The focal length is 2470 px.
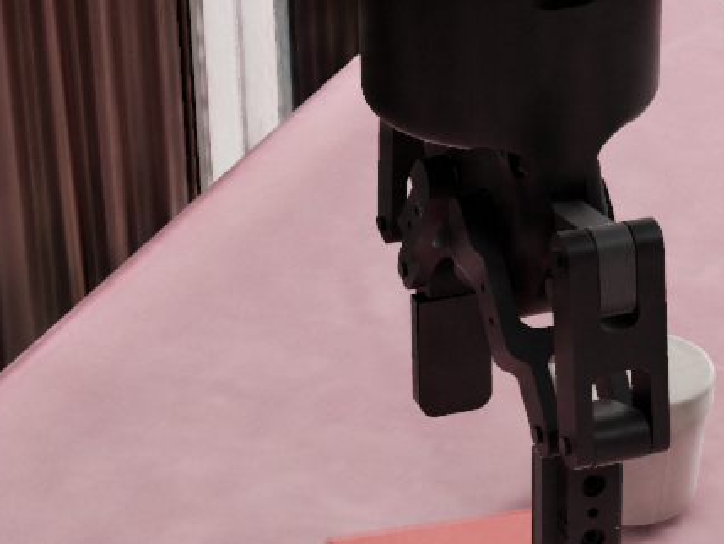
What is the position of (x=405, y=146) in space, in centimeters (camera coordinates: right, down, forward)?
(1.2, -3.5, 69.4)

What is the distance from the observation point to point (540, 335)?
2.019 ft

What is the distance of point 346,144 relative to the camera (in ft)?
3.754

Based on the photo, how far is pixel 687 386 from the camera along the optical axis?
2.757ft

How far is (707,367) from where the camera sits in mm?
851

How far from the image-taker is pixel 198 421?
92.8 cm

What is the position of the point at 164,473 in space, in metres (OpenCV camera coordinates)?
(-0.072, 0.073, 0.896)

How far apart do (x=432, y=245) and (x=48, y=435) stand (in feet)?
0.957

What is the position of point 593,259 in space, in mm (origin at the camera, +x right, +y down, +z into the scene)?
(54, -3, 577)

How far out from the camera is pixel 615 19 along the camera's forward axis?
1.937ft

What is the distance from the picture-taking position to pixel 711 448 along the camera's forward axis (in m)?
0.900

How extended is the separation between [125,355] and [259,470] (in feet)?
0.342

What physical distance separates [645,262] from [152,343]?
0.429 metres

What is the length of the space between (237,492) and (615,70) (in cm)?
33.1

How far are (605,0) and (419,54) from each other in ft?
0.150

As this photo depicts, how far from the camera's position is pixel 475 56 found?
1.926ft

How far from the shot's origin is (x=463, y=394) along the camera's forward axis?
0.715m

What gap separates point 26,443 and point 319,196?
230mm
